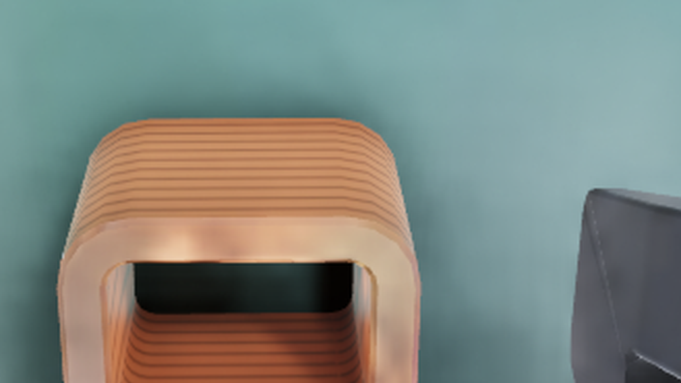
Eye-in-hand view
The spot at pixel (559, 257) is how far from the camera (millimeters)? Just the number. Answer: 141
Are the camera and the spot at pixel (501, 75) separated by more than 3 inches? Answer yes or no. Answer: Yes
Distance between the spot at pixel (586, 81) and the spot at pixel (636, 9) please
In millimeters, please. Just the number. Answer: 8
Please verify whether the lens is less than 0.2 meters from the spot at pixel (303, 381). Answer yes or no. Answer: Yes
